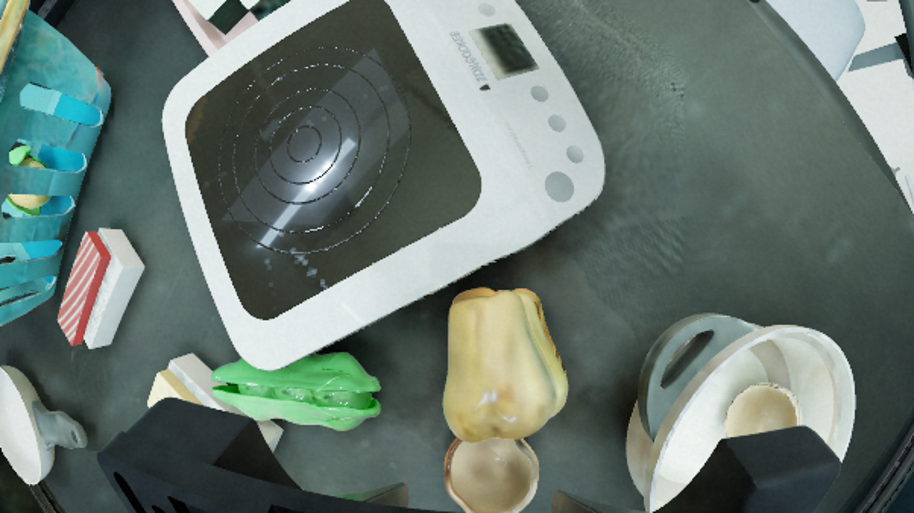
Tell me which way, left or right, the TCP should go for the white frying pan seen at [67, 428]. left
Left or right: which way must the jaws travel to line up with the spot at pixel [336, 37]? left
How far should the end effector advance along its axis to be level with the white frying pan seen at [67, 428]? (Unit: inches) 0.2 in
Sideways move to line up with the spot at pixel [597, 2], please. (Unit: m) 0.059 m to the right
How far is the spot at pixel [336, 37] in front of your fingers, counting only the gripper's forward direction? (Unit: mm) 62 mm
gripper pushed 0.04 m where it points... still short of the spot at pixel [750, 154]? yes
